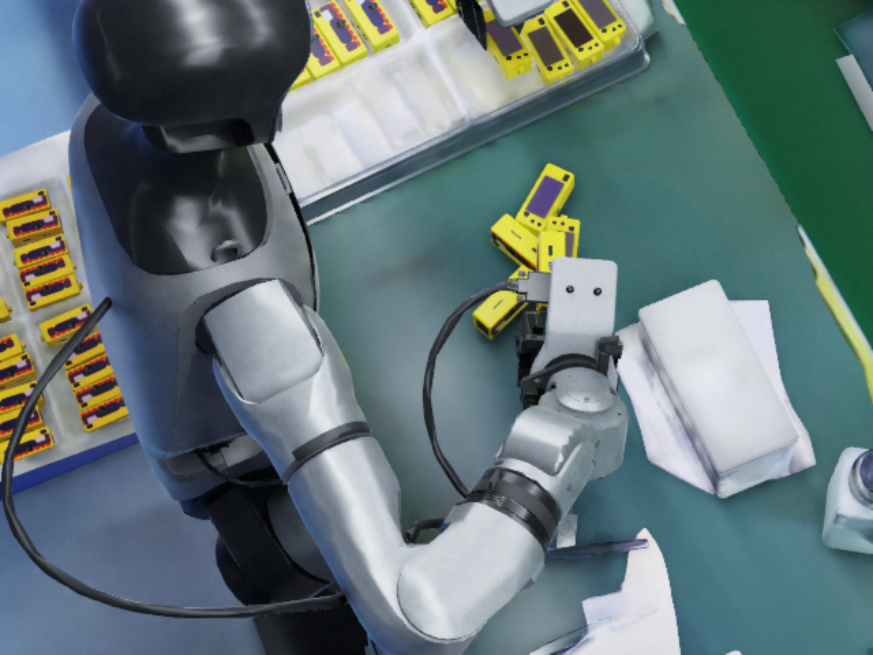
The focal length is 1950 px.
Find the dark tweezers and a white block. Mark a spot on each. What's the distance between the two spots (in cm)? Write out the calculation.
Dark tweezers: at (615, 546), depth ≈ 152.2 cm
White block: at (712, 371), depth ≈ 151.3 cm
Offset in the image plane ≈ 15.5 cm
Depth offset = 152.2 - 151.3 = 0.9 cm
Straight-line distance = √(offset in the image plane² + depth offset²) = √(15.5² + 0.9²) = 15.5 cm
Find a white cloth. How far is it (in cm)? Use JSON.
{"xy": [652, 610], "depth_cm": 149.8}
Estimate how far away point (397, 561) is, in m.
1.220
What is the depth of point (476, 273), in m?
1.625
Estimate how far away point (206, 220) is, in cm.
128.0
